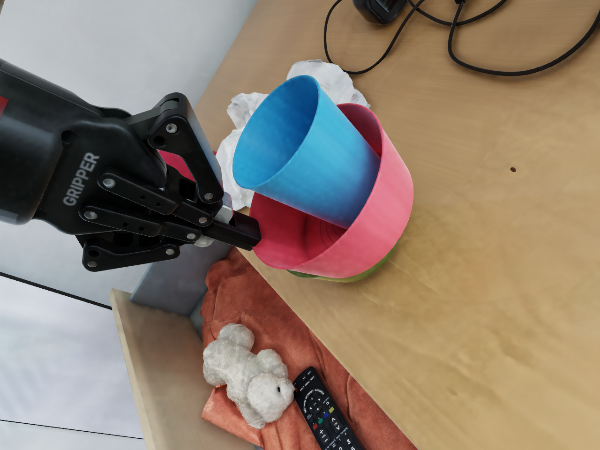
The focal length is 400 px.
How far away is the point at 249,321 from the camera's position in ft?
2.276

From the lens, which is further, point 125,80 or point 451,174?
point 125,80

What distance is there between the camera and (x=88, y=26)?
2.398 ft

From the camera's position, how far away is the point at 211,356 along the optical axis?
0.612 m

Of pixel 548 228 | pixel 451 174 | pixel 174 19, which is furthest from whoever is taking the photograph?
pixel 174 19

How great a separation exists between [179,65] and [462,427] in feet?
2.722

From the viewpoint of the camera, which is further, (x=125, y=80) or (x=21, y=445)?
(x=21, y=445)

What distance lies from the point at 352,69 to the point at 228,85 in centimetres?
32.5

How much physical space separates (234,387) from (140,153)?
484mm

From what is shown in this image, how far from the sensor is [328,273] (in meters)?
0.248

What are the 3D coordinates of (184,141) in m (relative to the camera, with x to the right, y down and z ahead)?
(-0.059, -0.042, 0.202)

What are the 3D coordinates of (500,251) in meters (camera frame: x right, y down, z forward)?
(0.135, 0.018, 0.267)

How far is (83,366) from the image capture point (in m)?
0.931

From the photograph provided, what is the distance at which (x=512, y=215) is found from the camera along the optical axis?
0.888 ft

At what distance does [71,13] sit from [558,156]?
80.7 centimetres

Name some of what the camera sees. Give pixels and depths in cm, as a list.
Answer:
- black cable (450, 38): 36.9 cm
- black tv remote (338, 427): 51.5 cm
- blue cup (291, 129): 27.0 cm
- white plush toy (249, 371): 59.4 cm

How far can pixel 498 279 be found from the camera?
0.856 feet

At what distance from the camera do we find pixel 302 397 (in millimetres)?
572
